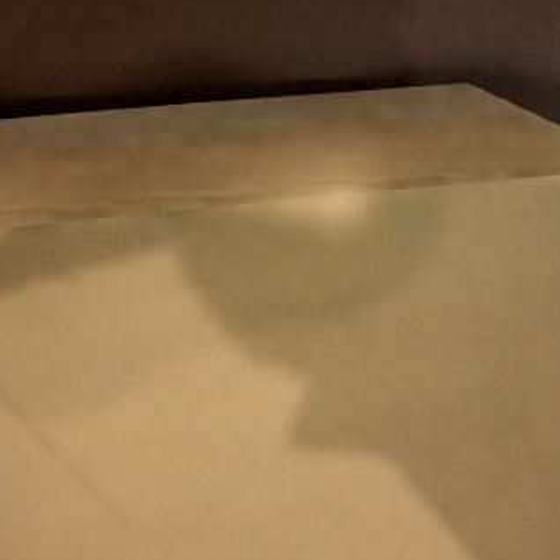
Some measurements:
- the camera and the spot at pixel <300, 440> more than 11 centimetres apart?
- yes
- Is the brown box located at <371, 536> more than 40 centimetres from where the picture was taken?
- no
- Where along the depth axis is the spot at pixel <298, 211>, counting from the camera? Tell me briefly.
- Close to 15 centimetres.
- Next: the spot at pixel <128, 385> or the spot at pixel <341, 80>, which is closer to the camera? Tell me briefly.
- the spot at pixel <128, 385>
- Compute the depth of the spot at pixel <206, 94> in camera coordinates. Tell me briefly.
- Roughly 19 centimetres from the viewpoint.
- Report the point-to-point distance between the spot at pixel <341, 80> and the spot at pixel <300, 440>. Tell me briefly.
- They're about 6 centimetres apart.
